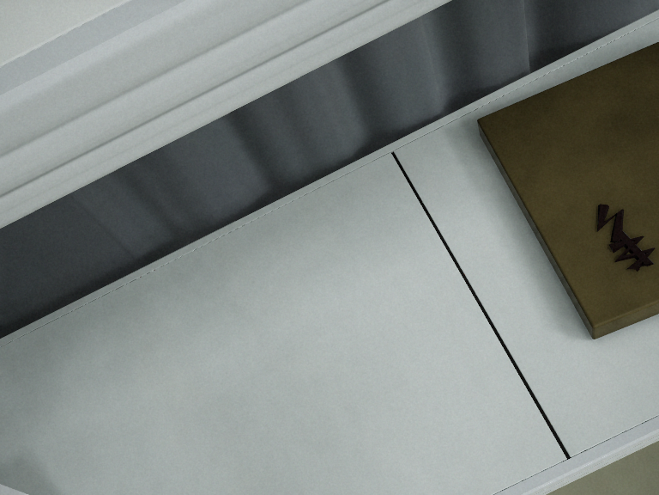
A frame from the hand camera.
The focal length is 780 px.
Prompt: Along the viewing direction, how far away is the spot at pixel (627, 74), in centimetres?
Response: 100.1 cm

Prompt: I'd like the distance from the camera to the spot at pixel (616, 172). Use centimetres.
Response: 93.7 cm

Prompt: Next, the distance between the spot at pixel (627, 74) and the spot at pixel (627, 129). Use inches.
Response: 3.5 in

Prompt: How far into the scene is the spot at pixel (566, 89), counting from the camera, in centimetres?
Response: 101.6 cm

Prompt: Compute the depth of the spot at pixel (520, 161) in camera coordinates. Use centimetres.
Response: 98.2 cm

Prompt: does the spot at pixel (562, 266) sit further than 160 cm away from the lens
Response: no

